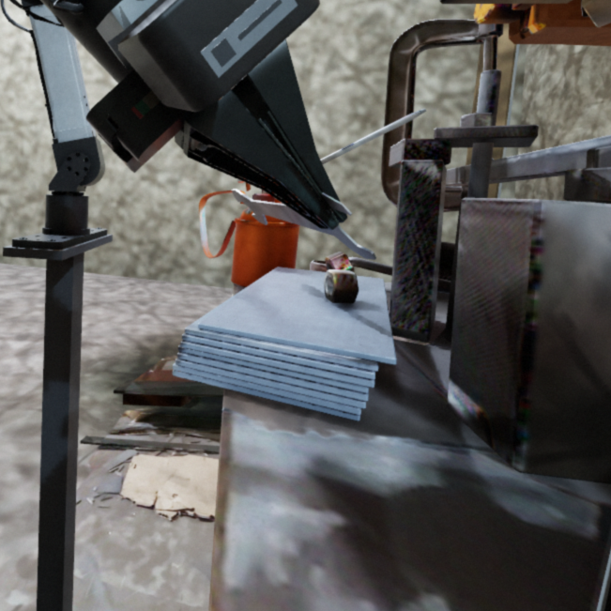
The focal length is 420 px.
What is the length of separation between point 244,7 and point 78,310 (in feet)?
2.000

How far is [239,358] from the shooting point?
0.706ft

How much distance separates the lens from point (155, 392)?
150.0cm

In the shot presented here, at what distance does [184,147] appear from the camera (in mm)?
183

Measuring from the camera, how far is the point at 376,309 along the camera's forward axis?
0.291 meters

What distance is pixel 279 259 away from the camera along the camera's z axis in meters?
0.440

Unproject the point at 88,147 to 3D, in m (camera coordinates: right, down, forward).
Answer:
(-0.306, -0.220, 0.492)

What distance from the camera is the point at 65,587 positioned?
2.219 feet

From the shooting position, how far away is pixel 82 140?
48.6cm

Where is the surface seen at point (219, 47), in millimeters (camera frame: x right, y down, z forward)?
(-19, -57, 80)

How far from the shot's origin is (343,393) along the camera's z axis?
213 millimetres

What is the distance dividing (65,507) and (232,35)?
0.751 m
